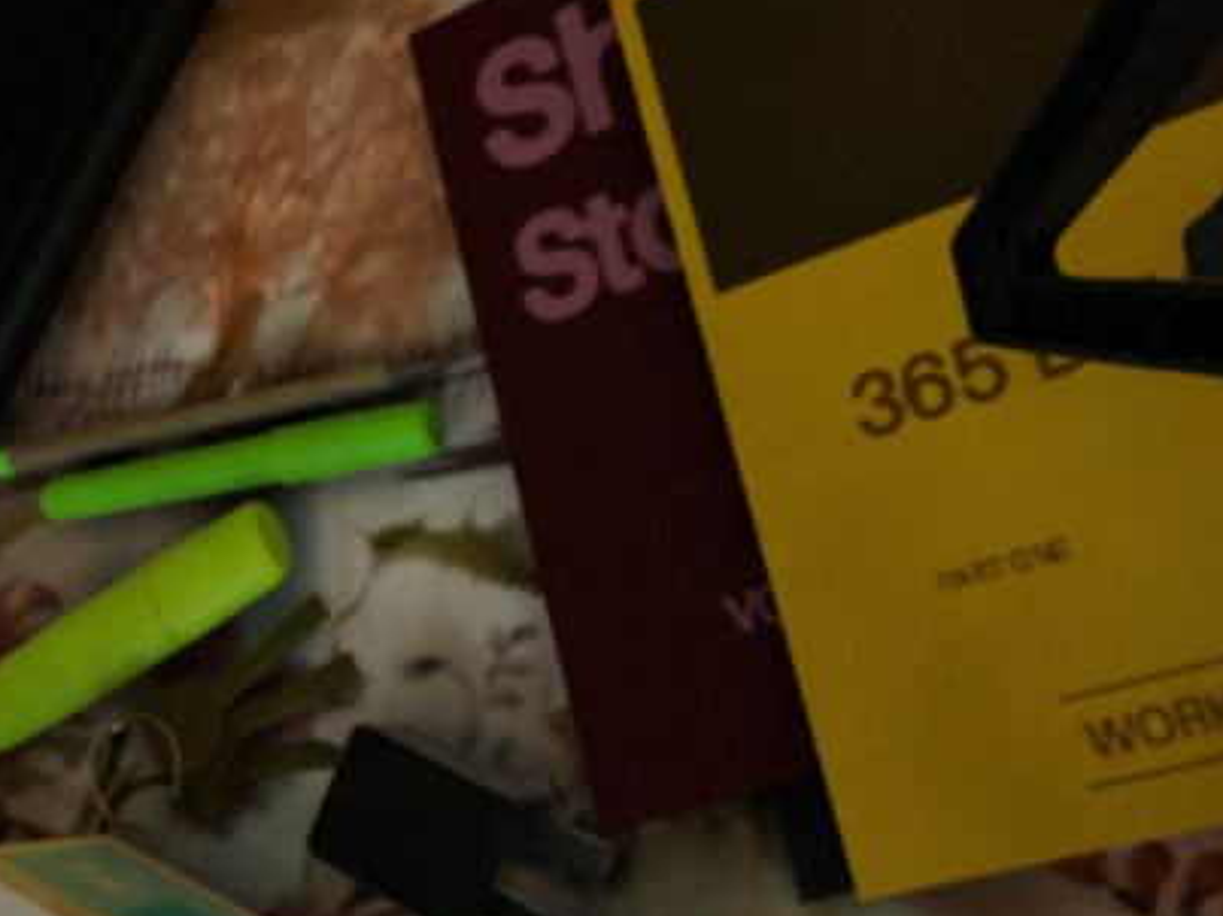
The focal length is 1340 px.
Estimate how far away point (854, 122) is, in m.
0.256
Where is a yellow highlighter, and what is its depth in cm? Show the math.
Location: (128, 641)
Endpoints: (41, 630), (87, 706)
Span in the image = sqrt((87 - 41)**2 + (706 - 630)**2) = 89 px
Real span ~ 2.3 cm
Distance from the camera = focal length * real span / span in the image = 1340 * 2.3 / 89 = 34.6 cm
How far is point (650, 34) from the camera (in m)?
0.279
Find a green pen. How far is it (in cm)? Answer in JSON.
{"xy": [107, 486], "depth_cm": 34.1}
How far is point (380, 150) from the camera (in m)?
0.351
